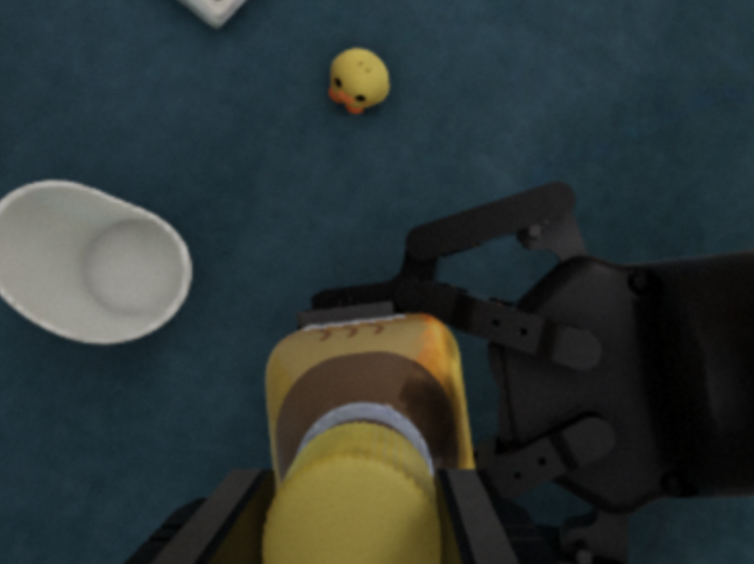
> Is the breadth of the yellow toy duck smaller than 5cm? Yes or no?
Yes
